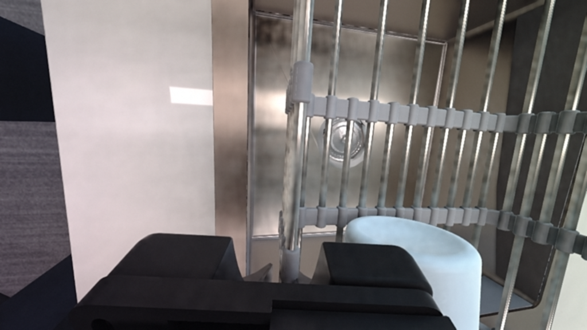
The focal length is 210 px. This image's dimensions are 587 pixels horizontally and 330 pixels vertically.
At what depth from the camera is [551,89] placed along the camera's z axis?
0.26m

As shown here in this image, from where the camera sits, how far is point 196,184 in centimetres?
15.8

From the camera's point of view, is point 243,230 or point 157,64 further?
point 243,230

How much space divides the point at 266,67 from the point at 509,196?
13.18 inches

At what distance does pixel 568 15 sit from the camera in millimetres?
245

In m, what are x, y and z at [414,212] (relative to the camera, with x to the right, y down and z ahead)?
(0.104, 0.041, 0.180)

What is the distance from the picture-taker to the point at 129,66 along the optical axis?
13.7cm

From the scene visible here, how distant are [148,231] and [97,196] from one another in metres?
0.04

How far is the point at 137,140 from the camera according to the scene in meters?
0.14

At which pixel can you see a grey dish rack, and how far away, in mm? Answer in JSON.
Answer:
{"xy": [296, 103], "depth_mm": 91}

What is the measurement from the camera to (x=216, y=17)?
0.458ft

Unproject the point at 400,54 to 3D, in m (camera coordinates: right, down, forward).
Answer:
(0.194, -0.201, 0.381)

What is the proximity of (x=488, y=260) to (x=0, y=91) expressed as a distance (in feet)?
2.44

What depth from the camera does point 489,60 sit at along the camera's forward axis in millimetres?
175

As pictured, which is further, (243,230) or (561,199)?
(561,199)

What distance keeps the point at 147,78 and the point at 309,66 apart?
0.12m

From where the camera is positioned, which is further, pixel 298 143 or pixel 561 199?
pixel 561 199

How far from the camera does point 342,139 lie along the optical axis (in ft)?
1.28
